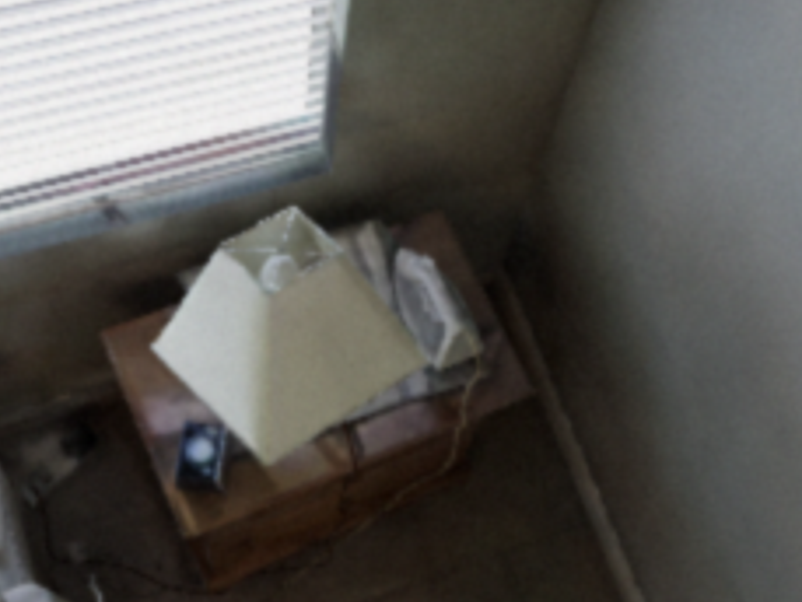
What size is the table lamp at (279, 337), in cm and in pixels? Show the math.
Real span ≈ 29.9 cm
Edges: (212, 259), (347, 416)
Span in the image = √((347 − 212)² + (416 − 259)²) = 207 px
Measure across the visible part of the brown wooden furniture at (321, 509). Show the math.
Real span ≈ 37.6 cm
Edges: (252, 539), (430, 463)
Span in the image = √((430 − 252)² + (539 − 463)²) = 194 px
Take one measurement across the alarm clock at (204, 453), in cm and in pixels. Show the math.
Real span ≈ 11.4 cm
Edges: (199, 493), (209, 423)
Span in the image = √((209 − 199)² + (493 − 423)²) = 71 px
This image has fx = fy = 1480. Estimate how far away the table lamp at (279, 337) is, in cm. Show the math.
Depth = focal length × real span / span in the image = 1480 × 29.9 / 207 = 213.8 cm
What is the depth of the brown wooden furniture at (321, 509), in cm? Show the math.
Depth = focal length × real span / span in the image = 1480 × 37.6 / 194 = 286.8 cm
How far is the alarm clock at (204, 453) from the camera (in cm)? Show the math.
Depth = focal length × real span / span in the image = 1480 × 11.4 / 71 = 237.6 cm
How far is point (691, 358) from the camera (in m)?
2.512
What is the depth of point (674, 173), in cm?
235.4
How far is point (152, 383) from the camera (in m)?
2.518
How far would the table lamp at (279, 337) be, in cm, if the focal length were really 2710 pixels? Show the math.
Depth = focal length × real span / span in the image = 2710 × 29.9 / 207 = 391.4 cm
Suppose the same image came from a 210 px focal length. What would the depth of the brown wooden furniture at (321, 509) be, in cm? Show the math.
Depth = focal length × real span / span in the image = 210 × 37.6 / 194 = 40.7 cm
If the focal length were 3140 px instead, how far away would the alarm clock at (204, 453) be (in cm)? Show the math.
Depth = focal length × real span / span in the image = 3140 × 11.4 / 71 = 504.2 cm
